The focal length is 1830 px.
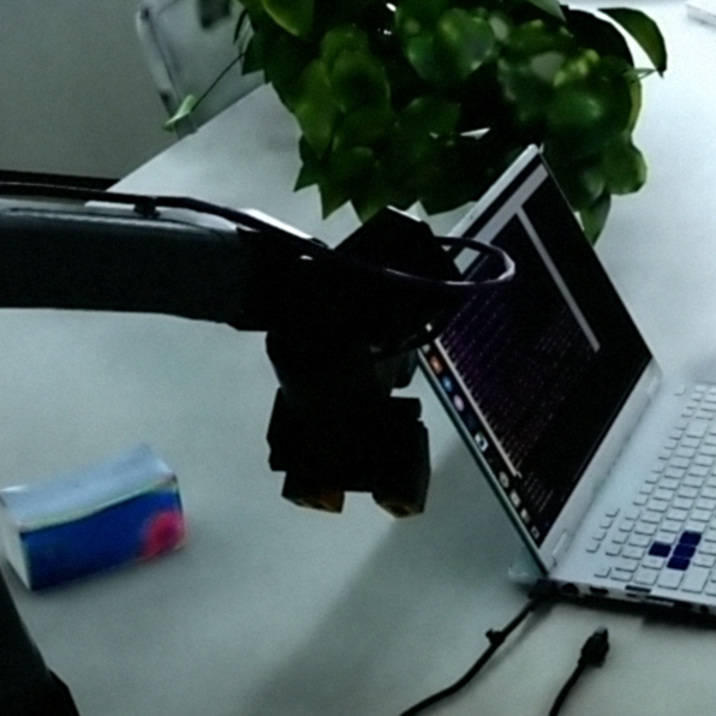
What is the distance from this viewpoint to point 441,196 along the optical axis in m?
1.71

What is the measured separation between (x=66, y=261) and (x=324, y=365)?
187mm

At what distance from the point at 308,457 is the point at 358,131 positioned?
0.68 m

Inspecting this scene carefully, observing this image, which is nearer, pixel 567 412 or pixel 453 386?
pixel 453 386

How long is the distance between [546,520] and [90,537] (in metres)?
0.36

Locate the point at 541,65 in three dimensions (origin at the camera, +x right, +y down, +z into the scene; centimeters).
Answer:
(17.3, -27.6, 172.2)

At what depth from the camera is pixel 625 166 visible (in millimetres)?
1782

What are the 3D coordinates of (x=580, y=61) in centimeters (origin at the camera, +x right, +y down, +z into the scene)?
(20.9, -27.7, 171.1)

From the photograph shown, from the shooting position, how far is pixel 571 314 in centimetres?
154.2

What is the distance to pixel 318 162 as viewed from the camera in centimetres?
187.4

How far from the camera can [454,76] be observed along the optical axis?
67.31 inches

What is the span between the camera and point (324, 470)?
3.863ft

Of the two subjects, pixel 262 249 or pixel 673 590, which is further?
pixel 673 590

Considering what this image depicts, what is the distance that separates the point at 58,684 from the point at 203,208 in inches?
11.23

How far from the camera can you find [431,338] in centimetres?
113.5

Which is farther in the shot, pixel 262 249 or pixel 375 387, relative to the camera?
pixel 375 387

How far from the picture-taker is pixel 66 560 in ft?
4.74
